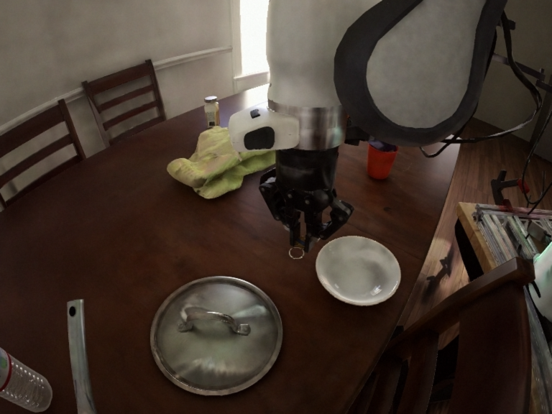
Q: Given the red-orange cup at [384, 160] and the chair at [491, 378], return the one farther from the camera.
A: the red-orange cup
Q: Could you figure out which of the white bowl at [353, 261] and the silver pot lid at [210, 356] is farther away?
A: the white bowl
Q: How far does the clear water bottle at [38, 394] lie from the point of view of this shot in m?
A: 0.207 m
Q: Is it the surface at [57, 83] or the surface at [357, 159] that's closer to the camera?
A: the surface at [357, 159]
